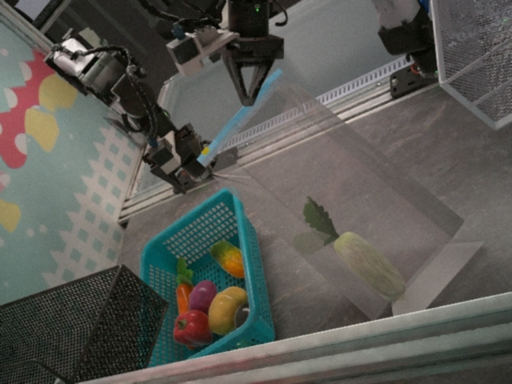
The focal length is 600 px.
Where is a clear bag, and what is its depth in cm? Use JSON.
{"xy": [354, 186], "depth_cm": 84.7}
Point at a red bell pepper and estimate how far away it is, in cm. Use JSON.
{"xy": [200, 335], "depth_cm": 107.4}
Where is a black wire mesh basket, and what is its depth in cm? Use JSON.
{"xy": [119, 272], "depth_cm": 66.8}
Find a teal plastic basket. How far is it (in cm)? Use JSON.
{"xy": [253, 325], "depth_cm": 93.1}
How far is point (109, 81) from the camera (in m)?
1.050
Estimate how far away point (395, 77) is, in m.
1.218
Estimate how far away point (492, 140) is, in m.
0.975
